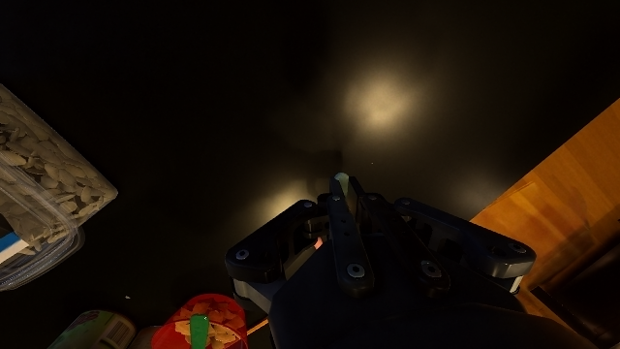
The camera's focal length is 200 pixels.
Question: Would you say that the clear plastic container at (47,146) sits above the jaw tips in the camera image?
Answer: Yes.

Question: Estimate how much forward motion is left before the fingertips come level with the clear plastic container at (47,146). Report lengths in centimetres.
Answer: Something like 2.8 centimetres.

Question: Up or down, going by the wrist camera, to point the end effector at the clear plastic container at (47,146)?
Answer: Direction: up.

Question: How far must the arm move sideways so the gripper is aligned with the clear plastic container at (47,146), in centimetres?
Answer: 26.6 centimetres left, more or less.

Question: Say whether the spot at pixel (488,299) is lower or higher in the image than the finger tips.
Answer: In the image, the spot at pixel (488,299) appears lower than the finger tips.

